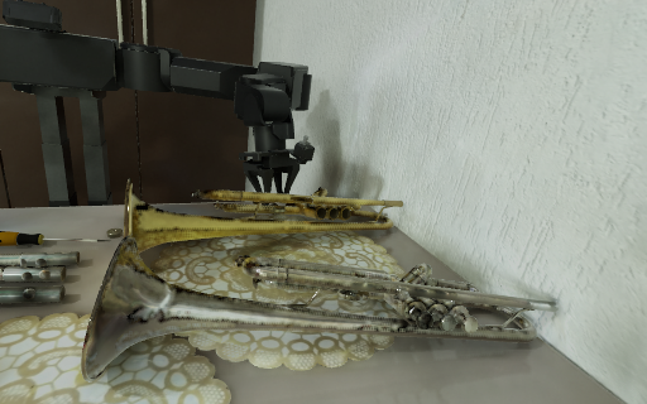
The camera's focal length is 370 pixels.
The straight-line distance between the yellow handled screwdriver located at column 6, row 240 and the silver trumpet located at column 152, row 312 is 32 cm.
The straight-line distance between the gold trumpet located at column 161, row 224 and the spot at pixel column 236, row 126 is 123 cm.
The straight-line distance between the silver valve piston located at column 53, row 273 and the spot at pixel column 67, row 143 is 78 cm.
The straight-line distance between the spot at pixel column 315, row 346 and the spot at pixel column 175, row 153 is 137 cm.
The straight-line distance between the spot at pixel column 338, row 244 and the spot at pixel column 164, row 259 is 27 cm.
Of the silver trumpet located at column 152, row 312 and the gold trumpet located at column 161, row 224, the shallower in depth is the silver trumpet.
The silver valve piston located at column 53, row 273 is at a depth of 43 cm.
